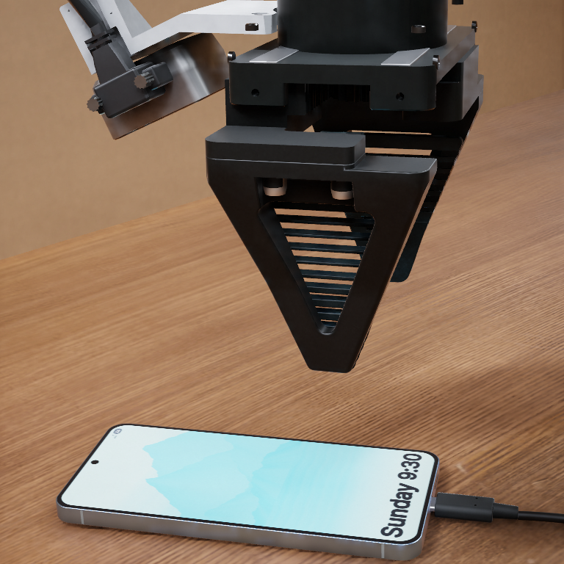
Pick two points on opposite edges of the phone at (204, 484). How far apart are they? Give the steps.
Real span ≈ 14.6 cm
Opposite edges: (75, 471), (430, 507)
Span in the image = √((430 − 75)² + (507 − 471)²) = 357 px
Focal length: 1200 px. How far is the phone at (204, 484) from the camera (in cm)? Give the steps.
Distance from the camera = focal length × real span / span in the image = 1200 × 14.6 / 357 = 49.1 cm
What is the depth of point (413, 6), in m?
0.378
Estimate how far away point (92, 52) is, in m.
0.403
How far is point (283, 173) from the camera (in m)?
0.351
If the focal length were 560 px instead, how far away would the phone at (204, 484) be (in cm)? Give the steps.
Distance from the camera = focal length × real span / span in the image = 560 × 14.6 / 357 = 22.9 cm
